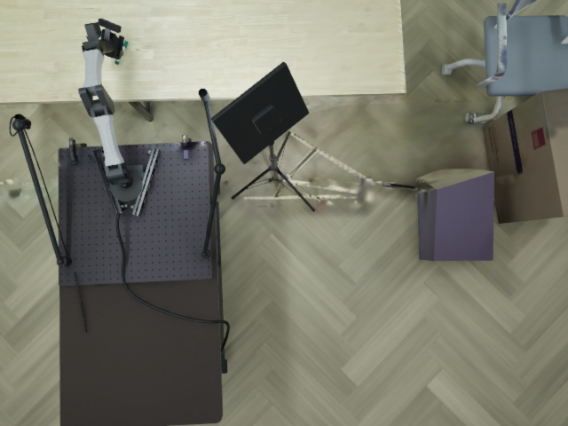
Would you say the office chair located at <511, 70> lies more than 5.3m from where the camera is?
Nope.
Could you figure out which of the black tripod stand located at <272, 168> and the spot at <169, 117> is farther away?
The spot at <169, 117>.
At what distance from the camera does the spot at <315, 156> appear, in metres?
The depth is 2.75m.
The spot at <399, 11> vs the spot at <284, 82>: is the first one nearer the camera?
Nope.
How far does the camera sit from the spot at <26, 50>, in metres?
Roughly 2.09m from the viewpoint.
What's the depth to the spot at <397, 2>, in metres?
I'd say 2.10m.
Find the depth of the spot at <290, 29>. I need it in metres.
2.09m.
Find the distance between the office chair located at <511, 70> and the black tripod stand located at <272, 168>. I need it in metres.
Roughly 1.34m.
